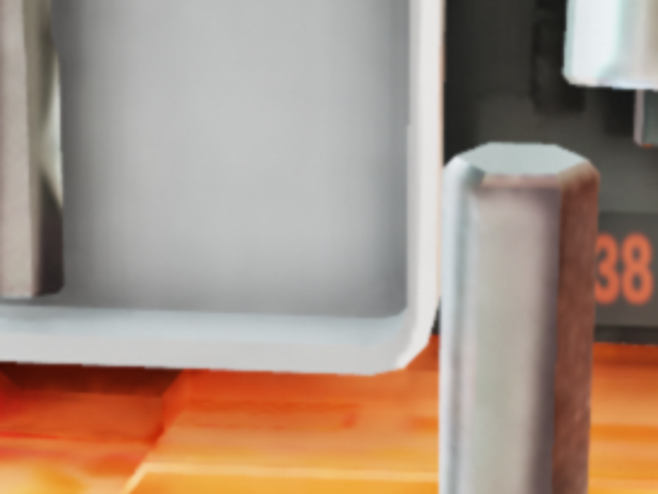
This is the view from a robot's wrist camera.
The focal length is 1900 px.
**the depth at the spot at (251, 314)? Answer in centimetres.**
10.0 centimetres.

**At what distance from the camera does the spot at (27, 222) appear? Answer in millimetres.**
96 millimetres.

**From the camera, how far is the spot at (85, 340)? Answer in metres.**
0.093 metres.

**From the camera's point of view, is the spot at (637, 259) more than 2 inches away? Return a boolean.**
True

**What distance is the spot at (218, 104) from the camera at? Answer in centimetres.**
9.9 centimetres.

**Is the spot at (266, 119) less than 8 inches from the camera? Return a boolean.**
True

